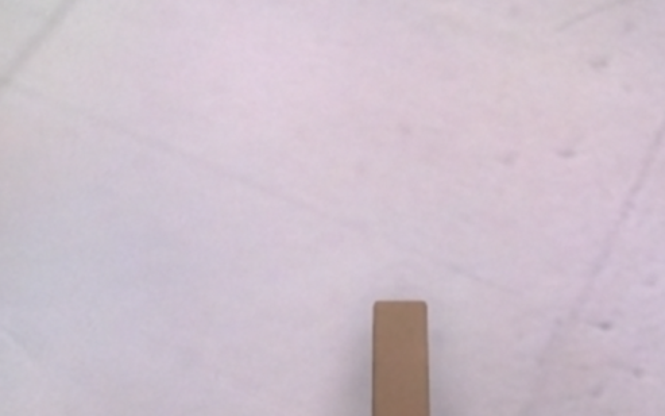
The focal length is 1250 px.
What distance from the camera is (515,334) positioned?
223 millimetres

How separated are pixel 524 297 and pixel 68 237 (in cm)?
8.6

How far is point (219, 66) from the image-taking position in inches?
10.26

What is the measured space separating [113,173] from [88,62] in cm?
2.9

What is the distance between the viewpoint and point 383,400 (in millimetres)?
182

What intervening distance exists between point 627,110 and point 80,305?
0.114m

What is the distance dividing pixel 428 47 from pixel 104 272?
0.082m

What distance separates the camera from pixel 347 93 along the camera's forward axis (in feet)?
0.838

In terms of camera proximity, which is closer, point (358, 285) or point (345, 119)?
point (358, 285)

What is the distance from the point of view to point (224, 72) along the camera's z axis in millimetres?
260

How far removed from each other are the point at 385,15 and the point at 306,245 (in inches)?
2.34

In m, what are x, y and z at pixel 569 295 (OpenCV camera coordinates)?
(0.044, 0.016, 0.227)

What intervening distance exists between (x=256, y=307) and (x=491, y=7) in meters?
0.086

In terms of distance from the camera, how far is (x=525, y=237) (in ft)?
0.770

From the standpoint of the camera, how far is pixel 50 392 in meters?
0.220

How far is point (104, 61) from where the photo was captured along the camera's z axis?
26.2 cm

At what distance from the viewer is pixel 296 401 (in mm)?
217

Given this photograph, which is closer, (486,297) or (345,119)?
(486,297)

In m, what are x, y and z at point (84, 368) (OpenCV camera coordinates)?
(-0.044, 0.028, 0.223)

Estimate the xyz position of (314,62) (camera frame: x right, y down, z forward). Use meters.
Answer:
(-0.004, -0.030, 0.260)
